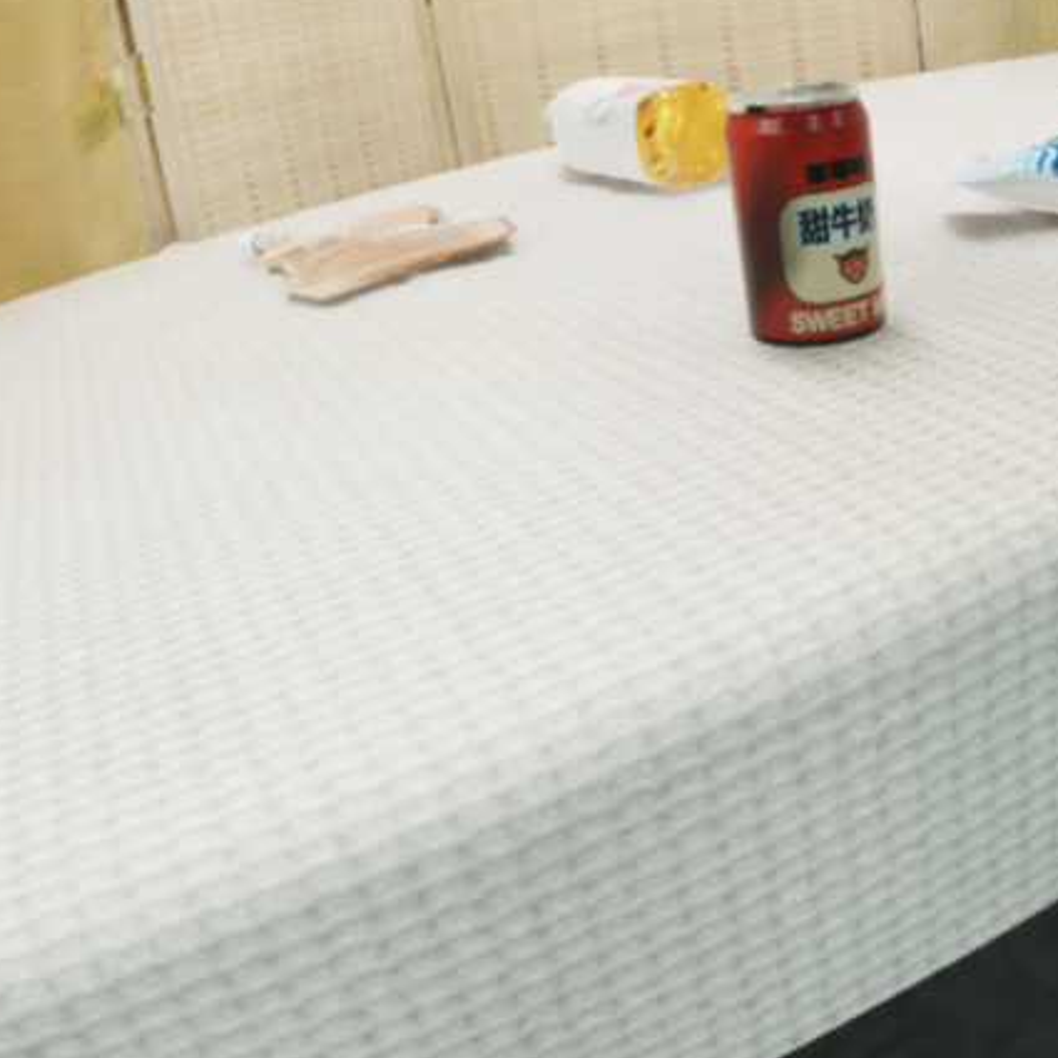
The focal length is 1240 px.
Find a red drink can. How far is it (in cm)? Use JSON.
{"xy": [825, 222], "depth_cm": 41.2}
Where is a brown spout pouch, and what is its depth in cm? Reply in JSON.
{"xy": [399, 232], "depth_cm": 68.3}
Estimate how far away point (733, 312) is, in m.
0.486
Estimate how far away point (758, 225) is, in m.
0.420
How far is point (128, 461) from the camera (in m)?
0.441
